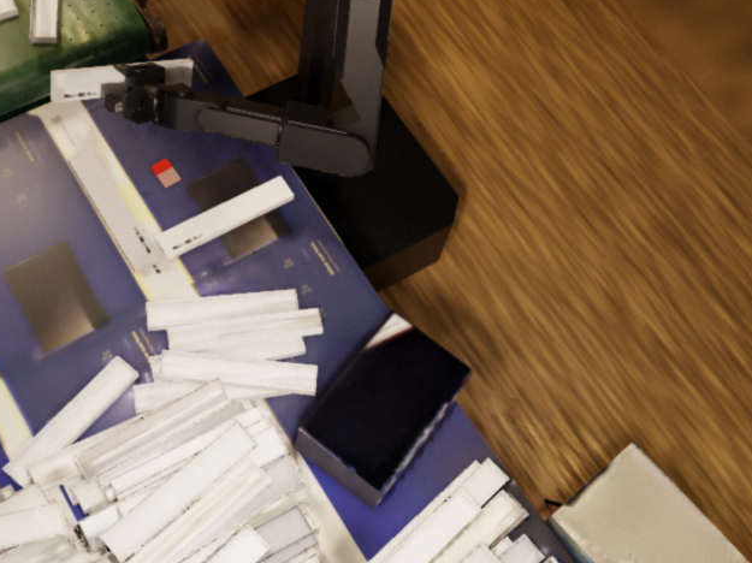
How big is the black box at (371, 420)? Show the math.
Actual span ≈ 31.8 cm
Opposite edges: (330, 476), (433, 340)
Apparent span = √((433 − 330)² + (476 − 340)²) = 171 px
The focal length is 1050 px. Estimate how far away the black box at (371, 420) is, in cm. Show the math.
Distance = focal length × actual span / apparent span = 1050 × 31.8 / 171 = 195.3 cm
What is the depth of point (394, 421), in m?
1.895
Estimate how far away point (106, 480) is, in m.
1.888
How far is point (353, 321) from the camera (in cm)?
209.8
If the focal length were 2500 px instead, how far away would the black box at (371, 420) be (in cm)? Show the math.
Distance = focal length × actual span / apparent span = 2500 × 31.8 / 171 = 464.9 cm
